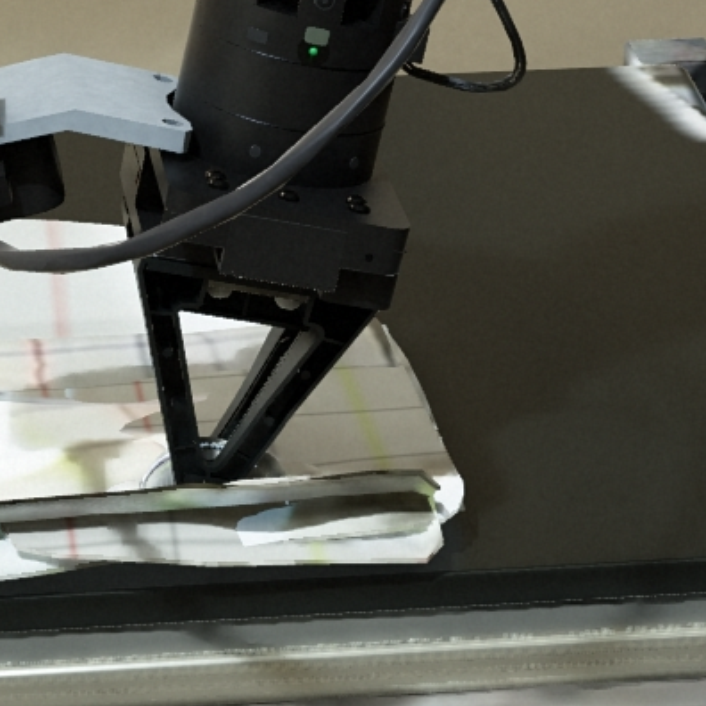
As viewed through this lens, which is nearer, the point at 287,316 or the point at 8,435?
the point at 287,316

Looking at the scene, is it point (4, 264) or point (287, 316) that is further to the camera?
point (287, 316)

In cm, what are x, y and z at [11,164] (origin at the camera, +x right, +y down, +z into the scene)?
(-9.1, -5.0, 92.3)

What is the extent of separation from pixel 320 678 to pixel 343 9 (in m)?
0.186

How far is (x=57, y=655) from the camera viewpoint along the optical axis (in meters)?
0.950

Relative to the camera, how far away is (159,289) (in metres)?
0.932

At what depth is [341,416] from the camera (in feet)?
3.384

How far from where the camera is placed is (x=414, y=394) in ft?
3.441

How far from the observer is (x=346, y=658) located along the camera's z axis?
95.2 cm

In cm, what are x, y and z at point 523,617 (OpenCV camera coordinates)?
(4.8, 7.4, 96.6)

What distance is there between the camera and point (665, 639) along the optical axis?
959 mm

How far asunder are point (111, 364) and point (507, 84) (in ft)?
0.678

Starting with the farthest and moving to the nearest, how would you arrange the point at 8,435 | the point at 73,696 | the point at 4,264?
1. the point at 8,435
2. the point at 73,696
3. the point at 4,264

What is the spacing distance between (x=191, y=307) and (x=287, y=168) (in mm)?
163

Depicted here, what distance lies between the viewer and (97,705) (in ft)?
3.114

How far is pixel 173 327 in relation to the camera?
0.949 metres

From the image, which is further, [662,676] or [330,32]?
[662,676]

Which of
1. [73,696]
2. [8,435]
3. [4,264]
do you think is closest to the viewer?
[4,264]

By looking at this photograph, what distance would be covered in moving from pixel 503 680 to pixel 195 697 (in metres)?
0.086

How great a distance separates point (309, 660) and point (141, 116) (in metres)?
0.158

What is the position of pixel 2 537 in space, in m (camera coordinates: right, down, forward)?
(-0.097, 0.051, 0.953)

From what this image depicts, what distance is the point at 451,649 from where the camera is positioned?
0.954 metres

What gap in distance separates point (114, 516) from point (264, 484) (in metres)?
0.045
